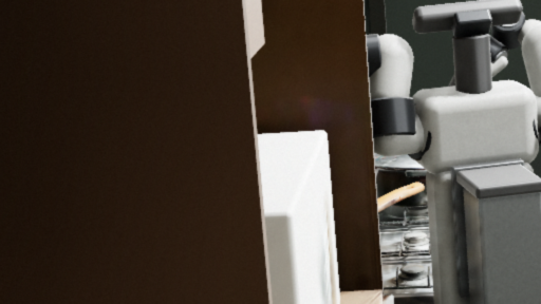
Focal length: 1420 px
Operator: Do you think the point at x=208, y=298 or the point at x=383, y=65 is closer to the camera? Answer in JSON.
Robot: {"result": "point at x=208, y=298"}
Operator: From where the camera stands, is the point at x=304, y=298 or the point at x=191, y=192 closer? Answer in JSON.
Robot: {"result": "point at x=191, y=192"}
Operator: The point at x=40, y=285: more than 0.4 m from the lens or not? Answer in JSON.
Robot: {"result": true}
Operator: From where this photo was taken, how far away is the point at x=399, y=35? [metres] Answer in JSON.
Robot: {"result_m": 4.72}
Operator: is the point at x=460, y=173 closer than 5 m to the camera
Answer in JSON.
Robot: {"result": true}
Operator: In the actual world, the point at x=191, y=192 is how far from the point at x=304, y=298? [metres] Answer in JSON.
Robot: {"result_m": 0.78}
